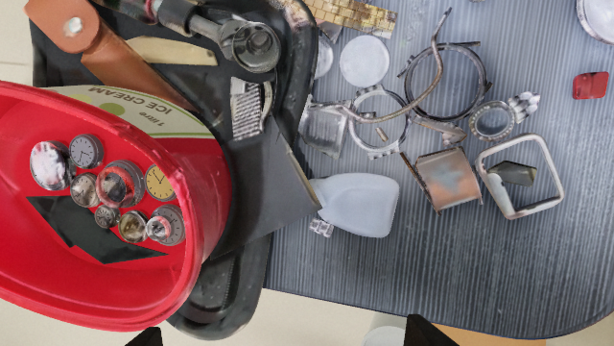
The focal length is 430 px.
depth of the orange-brown strap at pixel (76, 29):
26.9 cm
measured depth of the rectangular watch case at pixel (457, 186):
23.9 cm
distance between the flat black angular sheet at pixel (104, 241) and the silver square buckle at pixel (488, 180):
25.0 cm
z offset the flat black angular sheet at pixel (104, 241) from the silver square buckle at pixel (488, 180):
6.2 cm
depth reading for the round silver watch case at pixel (491, 112):
23.0 cm
the spot at (359, 10) to the orange-brown strap at pixel (76, 29) dist:
17.5 cm
distance between the rectangular watch case at pixel (457, 186) and the round silver watch case at pixel (491, 112):
4.3 cm
